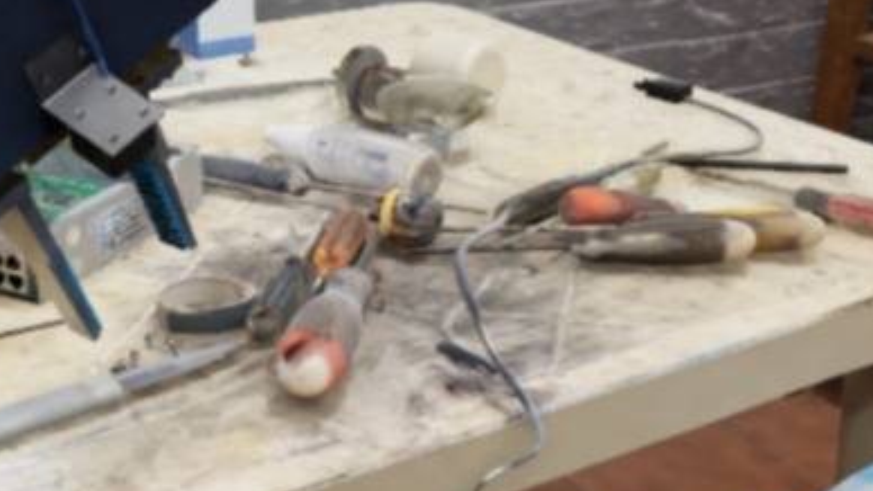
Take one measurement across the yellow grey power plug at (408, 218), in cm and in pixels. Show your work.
Actual size ≈ 4.8 cm
Opposite edges: (369, 214), (442, 223)
Size in the image = √((442 - 369)² + (223 - 214)²) = 74 px
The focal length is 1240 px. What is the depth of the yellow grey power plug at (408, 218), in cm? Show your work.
Distance from the camera = focal length × actual size / size in the image = 1240 × 4.8 / 74 = 80.4 cm
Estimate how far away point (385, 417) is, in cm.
60.4
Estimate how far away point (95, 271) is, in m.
0.776
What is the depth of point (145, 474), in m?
0.565
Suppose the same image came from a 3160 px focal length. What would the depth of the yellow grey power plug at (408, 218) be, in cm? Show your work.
Distance from the camera = focal length × actual size / size in the image = 3160 × 4.8 / 74 = 205.0 cm
